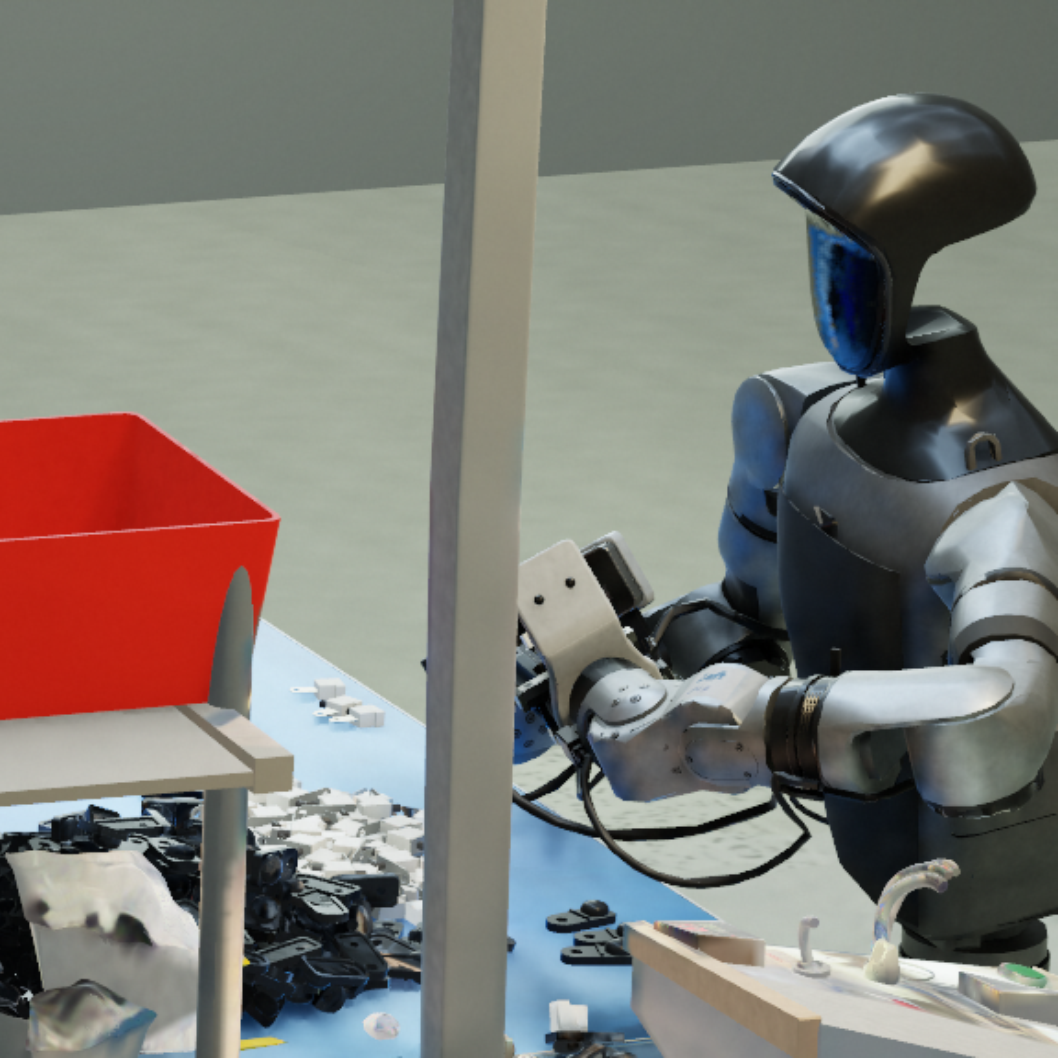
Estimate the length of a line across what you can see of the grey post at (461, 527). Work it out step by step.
True size ≈ 4.9 cm
Endpoints: (430, 526), (519, 530)
Size in the image = sqrt((519 - 430)^2 + (530 - 526)^2) = 89 px
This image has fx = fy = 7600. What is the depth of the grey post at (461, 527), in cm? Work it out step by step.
Depth = focal length * true size / size in the image = 7600 * 4.9 / 89 = 418.4 cm
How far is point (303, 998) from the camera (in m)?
4.211
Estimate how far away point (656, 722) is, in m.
4.084
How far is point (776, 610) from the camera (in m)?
4.514
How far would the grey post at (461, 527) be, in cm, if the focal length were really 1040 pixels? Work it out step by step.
Depth = focal length * true size / size in the image = 1040 * 4.9 / 89 = 57.3 cm
